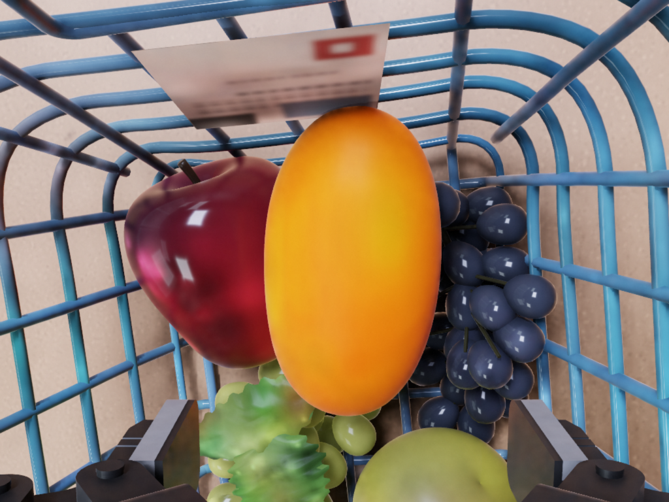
[request] Are the gripper and pixel (443, 344) aligned to within 0.02 m?
[reply] No
[request] How far must the end effector travel sideways and vertically to aim directly at the basket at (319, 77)? Report lengths in metres.
[reply] 0.009 m left, then 0.088 m up
[request] nearest to the jaws — pixel (226, 311) or the orange fruit at (352, 204)?
[reply] The orange fruit at (352, 204)
[request] Is pixel (132, 357) to the gripper's left or to its right?
[reply] Left
[request] How far does the hand need to go straight ahead to be even with the basket? Report lengths in metres.
[reply] About 0.042 m
